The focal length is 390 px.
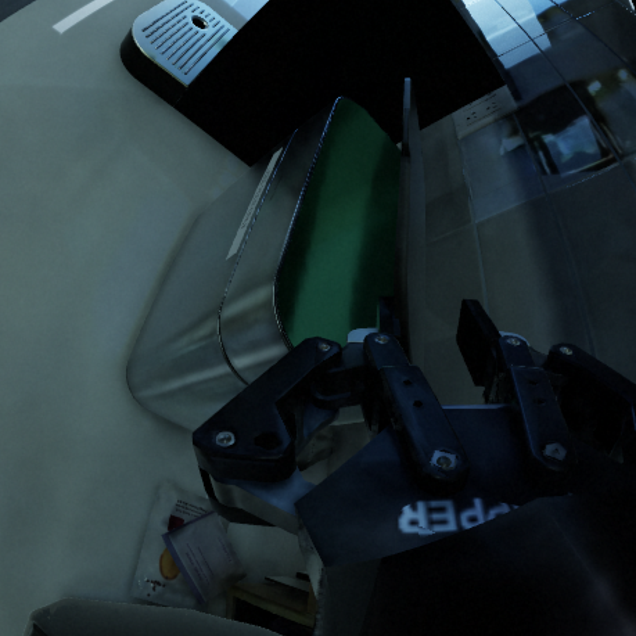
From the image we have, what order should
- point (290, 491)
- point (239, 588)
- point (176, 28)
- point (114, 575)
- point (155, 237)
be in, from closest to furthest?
point (290, 491) < point (114, 575) < point (239, 588) < point (155, 237) < point (176, 28)

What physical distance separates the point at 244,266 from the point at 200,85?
1.037ft

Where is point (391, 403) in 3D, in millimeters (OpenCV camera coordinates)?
(17, 21, 90)

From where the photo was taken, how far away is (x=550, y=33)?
488mm

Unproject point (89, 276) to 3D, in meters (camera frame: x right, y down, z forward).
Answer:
(-0.205, -0.033, 0.305)

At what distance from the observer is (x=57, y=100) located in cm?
30.0

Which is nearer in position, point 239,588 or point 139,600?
point 139,600

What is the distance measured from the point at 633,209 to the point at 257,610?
0.559 metres

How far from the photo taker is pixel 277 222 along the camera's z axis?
205 mm

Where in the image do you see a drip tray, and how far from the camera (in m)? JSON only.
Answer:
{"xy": [165, 47], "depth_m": 0.371}

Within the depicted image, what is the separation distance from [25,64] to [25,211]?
0.182 metres

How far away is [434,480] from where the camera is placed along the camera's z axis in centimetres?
6.8

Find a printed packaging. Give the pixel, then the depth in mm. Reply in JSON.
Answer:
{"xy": [175, 509], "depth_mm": 299}

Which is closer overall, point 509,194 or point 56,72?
point 56,72

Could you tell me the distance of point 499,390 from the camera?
0.108 m

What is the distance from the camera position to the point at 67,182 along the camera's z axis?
11.89 inches

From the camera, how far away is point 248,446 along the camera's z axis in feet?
0.267

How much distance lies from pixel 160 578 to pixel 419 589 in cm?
32.7

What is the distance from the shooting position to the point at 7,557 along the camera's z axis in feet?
0.612
